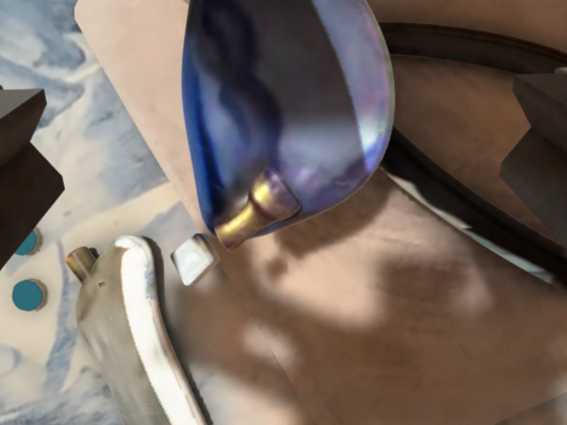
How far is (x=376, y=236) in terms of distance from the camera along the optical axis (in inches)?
9.17

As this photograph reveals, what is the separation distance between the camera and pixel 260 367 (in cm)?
24.4

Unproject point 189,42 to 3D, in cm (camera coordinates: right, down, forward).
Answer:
(-2.3, -4.2, 14.3)

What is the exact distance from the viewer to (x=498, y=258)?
0.745 ft

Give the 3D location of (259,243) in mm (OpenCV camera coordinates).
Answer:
(-10, 13, 238)

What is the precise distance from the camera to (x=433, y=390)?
0.232m

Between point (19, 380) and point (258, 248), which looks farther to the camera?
point (19, 380)

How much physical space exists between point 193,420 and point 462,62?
177mm

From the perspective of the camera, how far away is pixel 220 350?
246 mm

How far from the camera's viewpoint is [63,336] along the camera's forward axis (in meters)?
0.255

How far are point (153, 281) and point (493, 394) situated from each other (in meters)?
0.143

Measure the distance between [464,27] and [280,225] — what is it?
13.4 centimetres

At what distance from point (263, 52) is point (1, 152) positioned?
0.229 ft

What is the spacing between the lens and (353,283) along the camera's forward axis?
23.5cm

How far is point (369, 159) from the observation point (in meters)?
0.140

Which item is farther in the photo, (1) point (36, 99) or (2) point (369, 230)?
(2) point (369, 230)

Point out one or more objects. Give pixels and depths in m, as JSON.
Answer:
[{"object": "black handled pliers", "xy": [549, 251], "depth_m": 0.206}, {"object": "teal round tile", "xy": [23, 294], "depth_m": 0.249}, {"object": "blue glass cutter", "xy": [314, 81], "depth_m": 0.138}, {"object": "grey cutter grip", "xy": [157, 390], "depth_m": 0.235}]

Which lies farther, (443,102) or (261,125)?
(443,102)
